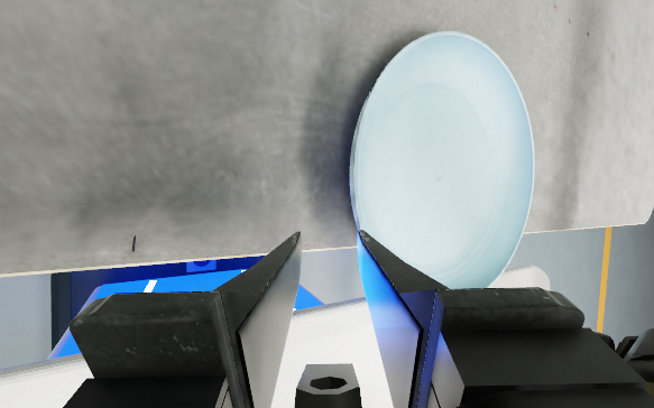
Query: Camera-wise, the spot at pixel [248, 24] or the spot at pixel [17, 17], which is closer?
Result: spot at pixel [17, 17]
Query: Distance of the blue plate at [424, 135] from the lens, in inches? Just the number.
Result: 8.3
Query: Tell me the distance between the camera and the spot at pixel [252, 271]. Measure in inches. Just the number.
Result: 3.6
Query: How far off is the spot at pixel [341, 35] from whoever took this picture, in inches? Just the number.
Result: 6.9
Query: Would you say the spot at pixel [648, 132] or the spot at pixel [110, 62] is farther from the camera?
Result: spot at pixel [648, 132]
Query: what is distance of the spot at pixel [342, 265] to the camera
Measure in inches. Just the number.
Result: 43.1
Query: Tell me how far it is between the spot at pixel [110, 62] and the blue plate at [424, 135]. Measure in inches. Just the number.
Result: 7.5
